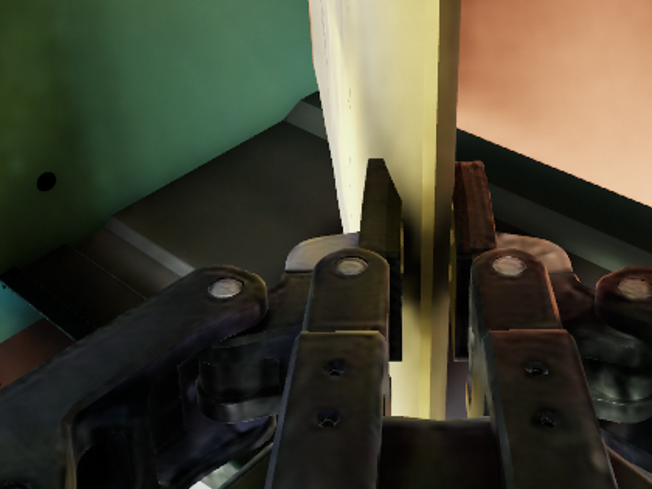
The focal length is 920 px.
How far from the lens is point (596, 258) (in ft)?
1.314

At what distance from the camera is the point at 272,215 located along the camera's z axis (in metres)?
0.443

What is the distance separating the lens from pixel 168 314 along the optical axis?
135 millimetres

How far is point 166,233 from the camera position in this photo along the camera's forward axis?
1.436ft

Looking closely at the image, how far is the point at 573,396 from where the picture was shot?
0.109 meters

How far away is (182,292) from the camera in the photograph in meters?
0.139

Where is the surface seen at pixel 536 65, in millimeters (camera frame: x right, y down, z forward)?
(88, -75, 374)

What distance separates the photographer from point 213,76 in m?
0.461

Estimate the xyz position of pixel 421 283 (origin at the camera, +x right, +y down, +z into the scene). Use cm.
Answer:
(1.7, 0.7, 16.4)

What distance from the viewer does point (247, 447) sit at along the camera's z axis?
0.483 feet

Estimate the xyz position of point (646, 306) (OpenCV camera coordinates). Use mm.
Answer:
(46, 9, 131)

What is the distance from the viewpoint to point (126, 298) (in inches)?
15.99
